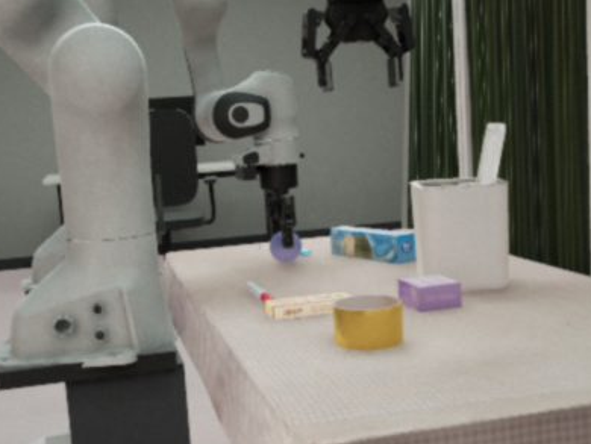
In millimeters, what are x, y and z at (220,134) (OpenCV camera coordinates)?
(-140, -164, 1531)

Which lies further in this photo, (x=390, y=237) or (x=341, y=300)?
(x=390, y=237)

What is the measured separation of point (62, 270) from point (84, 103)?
0.21 m

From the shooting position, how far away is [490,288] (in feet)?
4.17

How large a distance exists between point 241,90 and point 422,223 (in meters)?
0.47

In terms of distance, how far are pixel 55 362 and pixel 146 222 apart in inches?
7.71

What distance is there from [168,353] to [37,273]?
56.7cm

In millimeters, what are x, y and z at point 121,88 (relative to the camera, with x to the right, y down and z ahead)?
(-187, -143, 879)

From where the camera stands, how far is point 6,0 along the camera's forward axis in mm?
904

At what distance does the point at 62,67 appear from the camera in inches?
34.09

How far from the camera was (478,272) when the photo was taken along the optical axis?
49.66 inches

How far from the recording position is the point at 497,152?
1247mm

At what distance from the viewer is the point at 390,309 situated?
3.215ft

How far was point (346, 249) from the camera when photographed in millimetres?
1650

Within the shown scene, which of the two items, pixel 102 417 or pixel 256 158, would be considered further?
pixel 256 158

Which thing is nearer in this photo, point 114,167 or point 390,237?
point 114,167

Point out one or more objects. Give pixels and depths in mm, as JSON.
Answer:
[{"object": "purple ball", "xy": [290, 253], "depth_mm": 1599}, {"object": "white bin", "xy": [479, 214], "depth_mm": 1249}, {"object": "long blue package", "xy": [343, 237], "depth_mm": 1653}, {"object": "purple pack", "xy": [429, 291], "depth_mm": 1154}, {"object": "yellow tape roll", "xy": [372, 315], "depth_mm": 973}]

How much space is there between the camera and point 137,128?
3.086 feet
